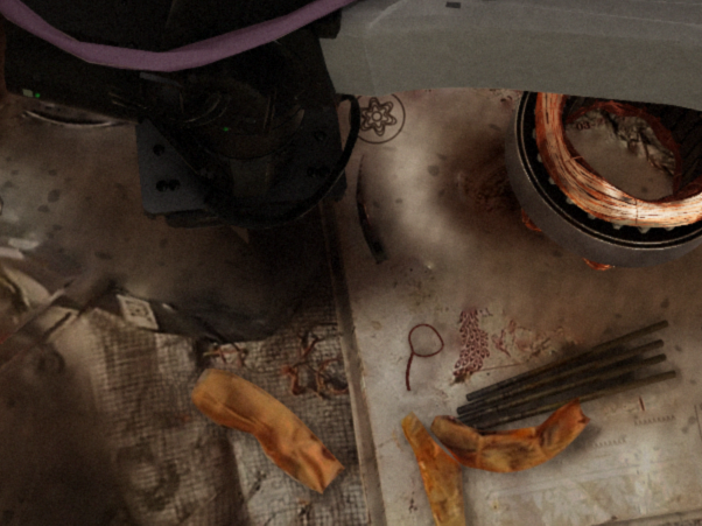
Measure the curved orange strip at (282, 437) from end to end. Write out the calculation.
Real size ≈ 9.1 cm
Edge pixels: (199, 378), (336, 475)
Size in the image = √((336 - 199)² + (475 - 378)²) = 168 px
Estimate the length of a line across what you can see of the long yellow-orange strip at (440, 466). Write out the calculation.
Real size ≈ 2.0 cm
Edge pixels: (421, 474), (457, 461)
Size in the image = √((457 - 421)² + (474 - 461)²) = 38 px
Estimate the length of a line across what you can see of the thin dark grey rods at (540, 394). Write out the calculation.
Real size ≈ 12.3 cm
Edge pixels: (459, 420), (665, 356)
Size in the image = √((665 - 459)² + (420 - 356)²) = 216 px
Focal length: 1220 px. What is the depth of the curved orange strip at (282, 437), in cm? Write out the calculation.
Depth = focal length · real size / size in the image = 1220 · 9.1 / 168 = 66.1 cm
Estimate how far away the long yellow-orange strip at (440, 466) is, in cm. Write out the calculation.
Depth = focal length · real size / size in the image = 1220 · 2.0 / 38 = 64.2 cm
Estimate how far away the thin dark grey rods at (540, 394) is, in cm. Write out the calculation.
Depth = focal length · real size / size in the image = 1220 · 12.3 / 216 = 69.5 cm
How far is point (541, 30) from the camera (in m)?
0.414
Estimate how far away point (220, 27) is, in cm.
43.1
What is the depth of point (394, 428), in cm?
66.1
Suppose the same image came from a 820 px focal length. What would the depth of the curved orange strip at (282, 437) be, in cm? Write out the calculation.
Depth = focal length · real size / size in the image = 820 · 9.1 / 168 = 44.4 cm
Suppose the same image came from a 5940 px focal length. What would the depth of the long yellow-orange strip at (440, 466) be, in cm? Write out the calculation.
Depth = focal length · real size / size in the image = 5940 · 2.0 / 38 = 312.6 cm
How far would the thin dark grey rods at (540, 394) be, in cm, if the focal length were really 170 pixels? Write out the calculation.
Depth = focal length · real size / size in the image = 170 · 12.3 / 216 = 9.7 cm
